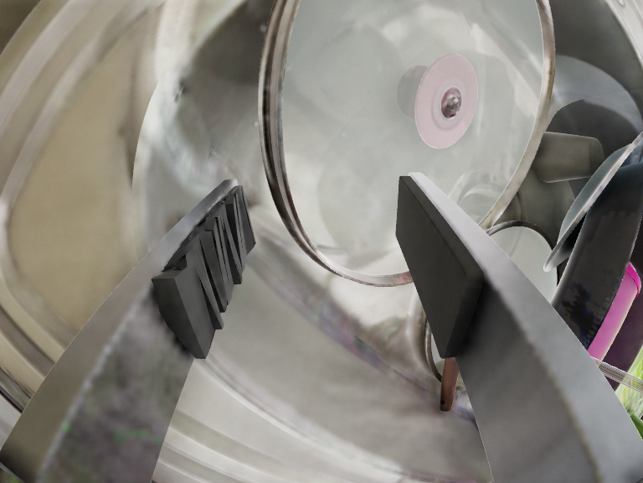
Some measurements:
[request] Tell which is farther away: pixel [291, 457] or pixel [558, 101].
Options: pixel [291, 457] | pixel [558, 101]
[reply] pixel [558, 101]
[request] Tell which is farther away: pixel [542, 153] or pixel [274, 90].
Options: pixel [274, 90] | pixel [542, 153]
[reply] pixel [542, 153]
[request] Tell which is farther away: pixel [315, 452] or pixel [583, 70].
Options: pixel [583, 70] | pixel [315, 452]
[reply] pixel [583, 70]
[request] Judge whether pixel [430, 396] lies more than 40 cm away from the camera.
Options: Yes | No
[reply] No
[request] Estimate, in the real 3D scene, the distance from pixel [315, 452] to pixel [542, 153].
Options: 29.9 cm | 55.8 cm | 104.1 cm | 194.3 cm
[reply] 29.9 cm
[request] Pixel [583, 70] from pixel [291, 457], distance?
Options: 37.5 cm | 24.5 cm | 57.5 cm | 88.1 cm
[reply] 37.5 cm
